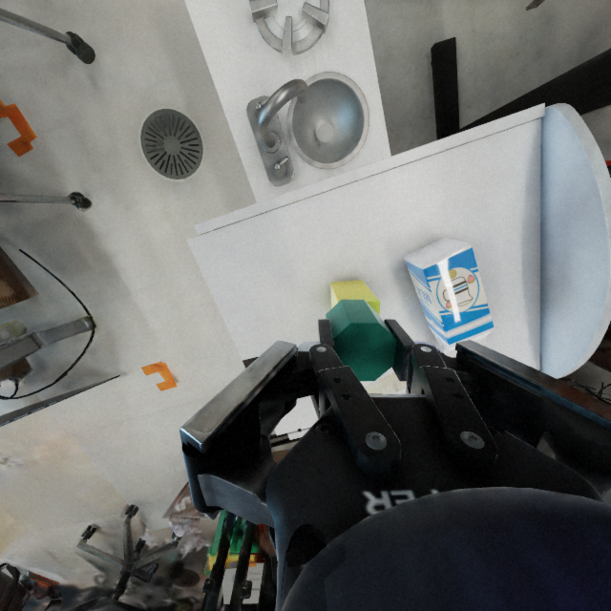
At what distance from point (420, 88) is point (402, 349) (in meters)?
1.096

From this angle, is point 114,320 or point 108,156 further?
point 114,320

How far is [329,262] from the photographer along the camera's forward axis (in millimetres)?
233

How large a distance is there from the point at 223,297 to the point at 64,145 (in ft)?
3.819

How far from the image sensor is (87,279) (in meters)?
1.078

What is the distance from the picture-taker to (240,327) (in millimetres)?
255

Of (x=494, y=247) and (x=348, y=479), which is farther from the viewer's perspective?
(x=494, y=247)

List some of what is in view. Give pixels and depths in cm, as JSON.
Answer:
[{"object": "grey sink bowl", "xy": [325, 133], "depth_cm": 57.6}, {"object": "blue white box", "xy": [440, 282], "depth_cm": 19.9}]

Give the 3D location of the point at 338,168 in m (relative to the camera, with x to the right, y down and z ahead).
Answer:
(0.070, -0.290, 0.543)

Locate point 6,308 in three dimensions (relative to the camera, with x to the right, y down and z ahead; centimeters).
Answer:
(-130.6, 1.5, 112.1)

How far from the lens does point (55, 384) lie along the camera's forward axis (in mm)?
1260

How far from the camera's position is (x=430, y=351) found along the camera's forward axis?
11.9 centimetres

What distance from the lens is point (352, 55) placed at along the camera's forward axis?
0.478 metres

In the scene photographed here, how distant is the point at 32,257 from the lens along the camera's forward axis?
104.5 cm

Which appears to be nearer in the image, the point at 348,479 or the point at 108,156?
the point at 348,479

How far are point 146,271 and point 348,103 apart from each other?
96.4 cm

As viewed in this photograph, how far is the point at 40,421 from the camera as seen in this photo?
134.0 centimetres

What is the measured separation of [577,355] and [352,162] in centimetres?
48.5
